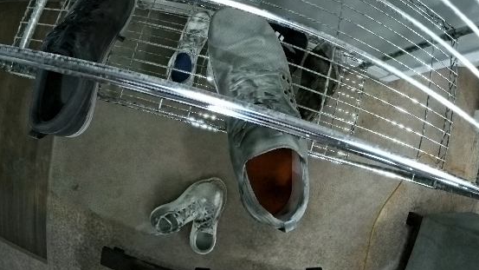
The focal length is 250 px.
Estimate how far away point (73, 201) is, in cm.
81.6
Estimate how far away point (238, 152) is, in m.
0.27
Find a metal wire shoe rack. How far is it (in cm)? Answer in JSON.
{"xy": [227, 106], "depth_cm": 7.5}
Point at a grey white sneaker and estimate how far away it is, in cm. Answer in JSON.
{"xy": [196, 200], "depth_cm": 85.1}
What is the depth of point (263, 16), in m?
0.08
